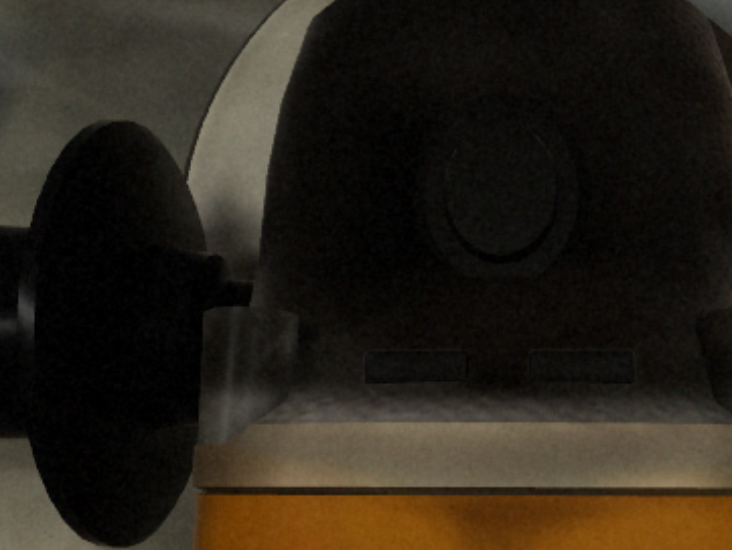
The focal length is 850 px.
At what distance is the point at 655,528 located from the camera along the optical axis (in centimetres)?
7.4

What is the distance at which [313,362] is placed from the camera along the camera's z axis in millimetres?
92

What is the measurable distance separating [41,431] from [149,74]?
178 mm

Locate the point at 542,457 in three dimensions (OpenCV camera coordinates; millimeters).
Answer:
(16, 17, 77)

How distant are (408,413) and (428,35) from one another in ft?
0.16

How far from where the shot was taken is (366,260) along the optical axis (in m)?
0.10

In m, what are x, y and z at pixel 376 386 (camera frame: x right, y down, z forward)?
(0.001, 0.011, 0.087)

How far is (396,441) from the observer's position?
80mm

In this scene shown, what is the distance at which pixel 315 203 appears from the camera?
0.10 m

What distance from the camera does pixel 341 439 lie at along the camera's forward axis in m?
0.08

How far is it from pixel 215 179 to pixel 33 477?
0.10 meters

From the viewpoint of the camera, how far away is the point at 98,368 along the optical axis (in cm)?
10.9

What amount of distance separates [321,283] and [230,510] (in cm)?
2.7

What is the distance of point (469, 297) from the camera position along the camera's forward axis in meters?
0.09
